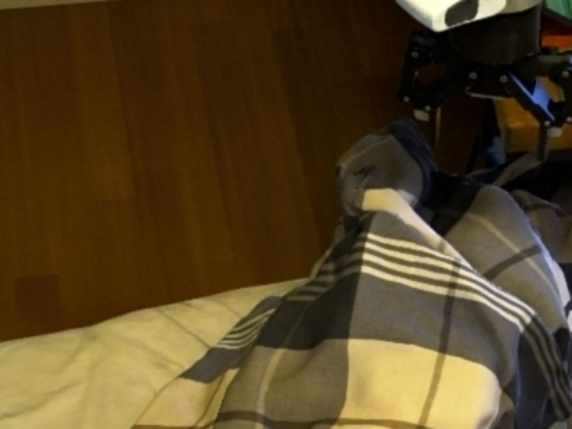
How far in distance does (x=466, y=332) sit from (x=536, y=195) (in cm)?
44.8

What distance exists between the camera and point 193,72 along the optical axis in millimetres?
3911

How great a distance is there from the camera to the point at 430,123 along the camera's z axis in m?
2.32

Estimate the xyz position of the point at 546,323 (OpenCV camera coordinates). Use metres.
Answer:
(0.222, 0.093, 2.367)

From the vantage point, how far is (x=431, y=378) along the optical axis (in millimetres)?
2287

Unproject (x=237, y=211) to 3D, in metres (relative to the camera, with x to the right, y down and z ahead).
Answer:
(-0.064, -0.005, 3.673)

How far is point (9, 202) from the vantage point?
369.8cm

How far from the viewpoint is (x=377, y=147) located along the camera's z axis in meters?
2.48

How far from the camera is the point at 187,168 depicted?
374.6cm

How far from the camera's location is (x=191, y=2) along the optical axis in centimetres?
404.4

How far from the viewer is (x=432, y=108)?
2305mm

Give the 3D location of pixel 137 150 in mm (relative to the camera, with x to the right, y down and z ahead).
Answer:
(-201, -88, 3778)

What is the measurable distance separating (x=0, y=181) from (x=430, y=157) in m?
1.32

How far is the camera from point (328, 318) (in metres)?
2.32
